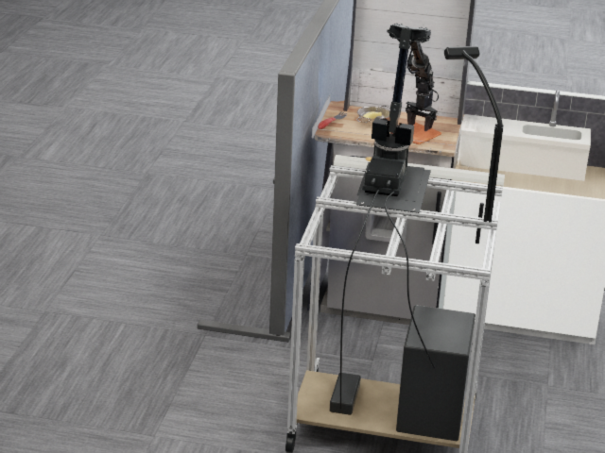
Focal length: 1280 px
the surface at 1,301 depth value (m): 3.90
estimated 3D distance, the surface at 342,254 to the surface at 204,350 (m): 0.84
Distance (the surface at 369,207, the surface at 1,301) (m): 1.30
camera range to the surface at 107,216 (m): 4.42
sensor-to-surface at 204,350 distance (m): 3.71
